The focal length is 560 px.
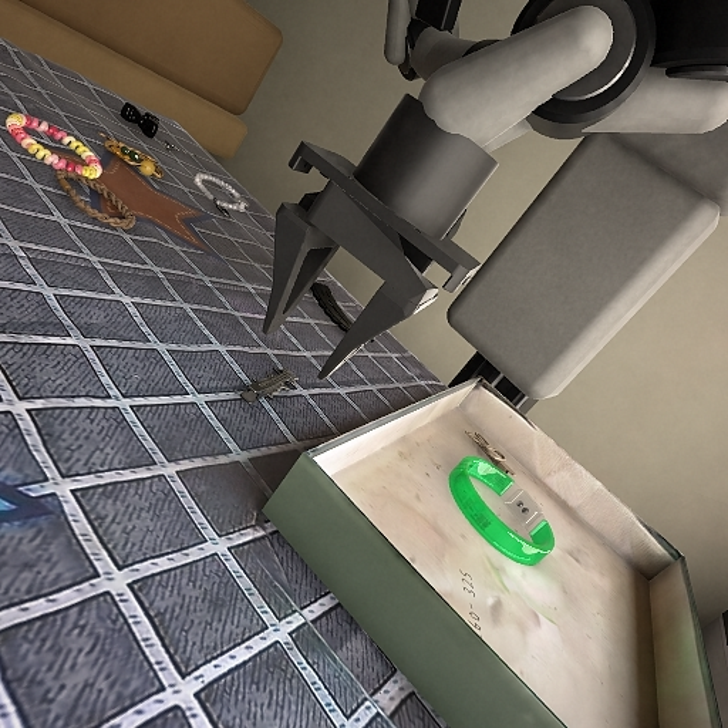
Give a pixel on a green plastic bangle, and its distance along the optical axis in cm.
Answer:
(526, 550), 33.1 cm

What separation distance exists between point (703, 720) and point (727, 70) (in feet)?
0.949

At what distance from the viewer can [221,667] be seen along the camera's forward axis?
0.178 metres

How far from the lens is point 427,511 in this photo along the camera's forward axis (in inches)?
12.68

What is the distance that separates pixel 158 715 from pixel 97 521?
67mm

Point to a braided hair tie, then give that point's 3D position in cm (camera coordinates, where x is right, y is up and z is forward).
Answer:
(124, 225), at (-16.4, 9.5, 38.3)

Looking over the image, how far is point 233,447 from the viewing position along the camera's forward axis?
27.2 cm

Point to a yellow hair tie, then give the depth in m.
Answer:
(127, 154), 0.484 m

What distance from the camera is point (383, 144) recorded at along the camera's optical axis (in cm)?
26.3

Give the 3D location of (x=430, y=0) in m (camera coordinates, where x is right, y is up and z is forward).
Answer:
(0.068, 0.375, 0.578)

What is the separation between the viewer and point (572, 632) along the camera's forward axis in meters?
0.312

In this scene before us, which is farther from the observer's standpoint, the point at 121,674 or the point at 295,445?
the point at 295,445

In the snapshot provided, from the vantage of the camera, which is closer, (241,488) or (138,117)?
(241,488)

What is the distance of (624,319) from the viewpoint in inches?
25.23

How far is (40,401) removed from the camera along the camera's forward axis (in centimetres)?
21.8

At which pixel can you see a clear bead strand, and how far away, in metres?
(225,205), 0.562 metres

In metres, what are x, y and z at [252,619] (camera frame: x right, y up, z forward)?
(-0.040, -0.091, 0.199)

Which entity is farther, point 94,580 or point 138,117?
point 138,117

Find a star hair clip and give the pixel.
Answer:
[277, 383]

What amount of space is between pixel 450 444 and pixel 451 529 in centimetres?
10.6

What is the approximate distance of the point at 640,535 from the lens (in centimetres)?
44.4

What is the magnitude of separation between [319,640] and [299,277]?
0.193 meters
